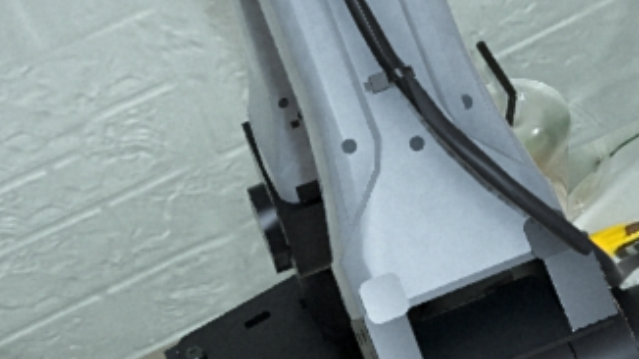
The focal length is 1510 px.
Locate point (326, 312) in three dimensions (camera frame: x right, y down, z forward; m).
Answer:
(0.004, 0.067, 0.765)

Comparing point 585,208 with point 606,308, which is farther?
point 585,208

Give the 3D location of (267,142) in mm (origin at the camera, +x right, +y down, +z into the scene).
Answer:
(-22, -16, 652)

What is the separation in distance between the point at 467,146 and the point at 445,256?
0.101ft

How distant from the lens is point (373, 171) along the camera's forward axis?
40.5cm

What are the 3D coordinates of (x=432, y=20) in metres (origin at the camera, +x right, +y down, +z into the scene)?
(0.031, -0.043, 0.410)

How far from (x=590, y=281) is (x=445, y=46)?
2.92 inches

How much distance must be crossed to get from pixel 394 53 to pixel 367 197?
39 mm

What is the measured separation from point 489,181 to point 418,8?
0.05m

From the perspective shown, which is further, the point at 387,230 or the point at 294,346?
the point at 294,346

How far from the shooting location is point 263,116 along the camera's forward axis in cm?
64.5

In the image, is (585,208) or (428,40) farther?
(585,208)

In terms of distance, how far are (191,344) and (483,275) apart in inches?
16.33

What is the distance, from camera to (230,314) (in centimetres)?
80.5

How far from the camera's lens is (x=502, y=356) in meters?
0.40

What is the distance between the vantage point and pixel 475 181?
0.40 meters

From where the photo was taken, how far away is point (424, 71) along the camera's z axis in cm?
40.7

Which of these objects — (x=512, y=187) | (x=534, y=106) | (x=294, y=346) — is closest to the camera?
(x=512, y=187)

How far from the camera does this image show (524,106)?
105.7 cm

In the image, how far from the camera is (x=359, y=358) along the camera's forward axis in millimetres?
770

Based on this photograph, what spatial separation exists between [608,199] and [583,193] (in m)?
0.02

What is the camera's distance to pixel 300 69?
0.41 meters

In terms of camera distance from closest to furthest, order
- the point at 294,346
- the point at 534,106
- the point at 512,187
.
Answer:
the point at 512,187 → the point at 294,346 → the point at 534,106
